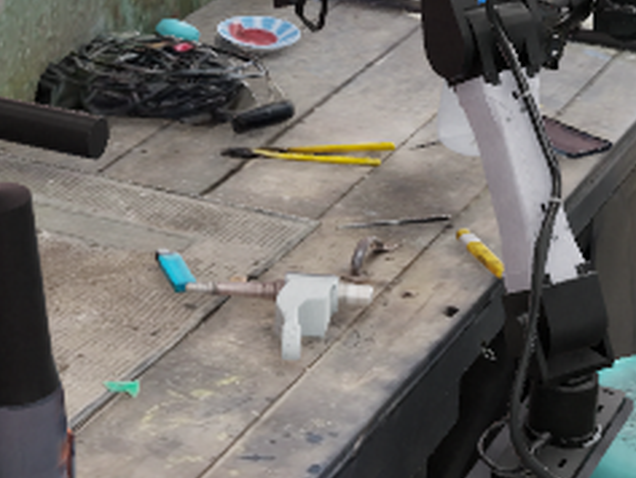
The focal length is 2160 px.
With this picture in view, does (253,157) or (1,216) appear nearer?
(1,216)

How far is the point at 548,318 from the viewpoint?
6.244 ft

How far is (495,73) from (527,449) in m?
0.333

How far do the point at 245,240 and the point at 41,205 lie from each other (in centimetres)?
24.0

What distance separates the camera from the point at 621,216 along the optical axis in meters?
2.738

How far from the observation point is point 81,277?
2.253 meters

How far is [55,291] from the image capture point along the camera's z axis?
2224mm

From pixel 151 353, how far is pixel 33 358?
25.22 inches

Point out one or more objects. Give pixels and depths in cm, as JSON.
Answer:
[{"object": "patterned plate", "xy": [250, 38], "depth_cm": 291.7}, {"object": "yellow handled pliers", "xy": [269, 151], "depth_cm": 256.3}]

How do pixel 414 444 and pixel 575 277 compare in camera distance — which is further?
pixel 414 444

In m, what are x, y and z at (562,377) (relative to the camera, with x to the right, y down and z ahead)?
(0.218, 0.123, 1.918)

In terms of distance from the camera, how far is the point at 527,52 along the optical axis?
1.931 meters

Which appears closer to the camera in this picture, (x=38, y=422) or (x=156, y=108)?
(x=38, y=422)

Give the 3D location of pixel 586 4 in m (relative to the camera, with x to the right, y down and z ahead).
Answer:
(0.319, -0.280, 2.567)

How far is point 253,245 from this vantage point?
2.335 metres

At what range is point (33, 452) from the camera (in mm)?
1485

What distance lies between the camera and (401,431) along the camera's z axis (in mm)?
2092

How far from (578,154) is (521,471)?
29.46 inches
